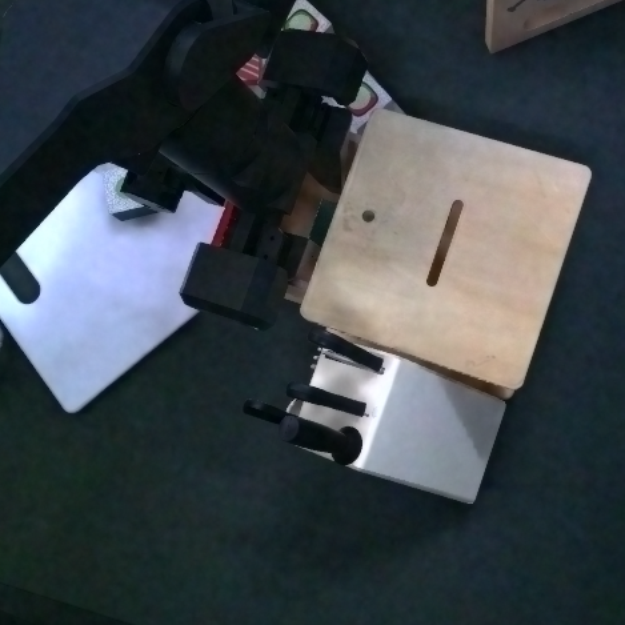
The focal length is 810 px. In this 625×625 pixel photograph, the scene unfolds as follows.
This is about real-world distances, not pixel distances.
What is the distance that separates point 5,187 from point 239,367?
36.4cm

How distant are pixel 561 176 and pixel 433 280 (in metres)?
0.14

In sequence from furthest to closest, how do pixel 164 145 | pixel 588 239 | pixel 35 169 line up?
1. pixel 588 239
2. pixel 164 145
3. pixel 35 169

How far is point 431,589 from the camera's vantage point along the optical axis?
58.7cm

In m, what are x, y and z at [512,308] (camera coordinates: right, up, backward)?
(0.126, 0.003, -0.503)

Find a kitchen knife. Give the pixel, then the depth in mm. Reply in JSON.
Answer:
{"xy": [320, 396], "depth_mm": 460}

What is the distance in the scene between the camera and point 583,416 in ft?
1.93

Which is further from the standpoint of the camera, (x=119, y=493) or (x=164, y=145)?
(x=119, y=493)

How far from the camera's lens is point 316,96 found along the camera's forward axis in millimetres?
509

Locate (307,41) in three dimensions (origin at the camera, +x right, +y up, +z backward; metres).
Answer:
(-0.003, 0.166, -0.499)

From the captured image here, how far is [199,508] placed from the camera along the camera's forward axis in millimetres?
628

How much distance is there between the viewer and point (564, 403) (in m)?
0.59

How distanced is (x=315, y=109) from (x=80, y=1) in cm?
20.8

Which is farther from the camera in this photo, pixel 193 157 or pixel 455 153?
pixel 455 153

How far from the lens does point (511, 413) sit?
23.52 inches

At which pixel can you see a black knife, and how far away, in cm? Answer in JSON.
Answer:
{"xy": [341, 352], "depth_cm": 46.5}

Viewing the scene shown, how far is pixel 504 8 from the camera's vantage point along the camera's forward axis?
22.94 inches

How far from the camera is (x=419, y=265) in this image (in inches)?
20.39

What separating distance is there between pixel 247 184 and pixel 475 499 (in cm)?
28.3
